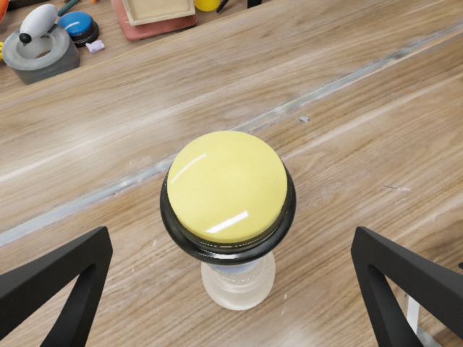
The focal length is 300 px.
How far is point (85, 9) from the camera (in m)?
0.76
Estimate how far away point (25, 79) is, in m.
0.61
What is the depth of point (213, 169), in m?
0.17
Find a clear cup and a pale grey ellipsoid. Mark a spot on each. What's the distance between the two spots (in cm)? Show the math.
Clear cup: pixel (227, 288), depth ≈ 29.5 cm
Pale grey ellipsoid: pixel (43, 14), depth ≈ 60.8 cm
Difference in the image plane ≈ 58.4 cm
Depth difference = 60.8 − 29.5 = 31.3 cm
Straight-line distance = √(difference in the image plane² + depth difference²) = √(58.4² + 31.3²) = 66.3 cm
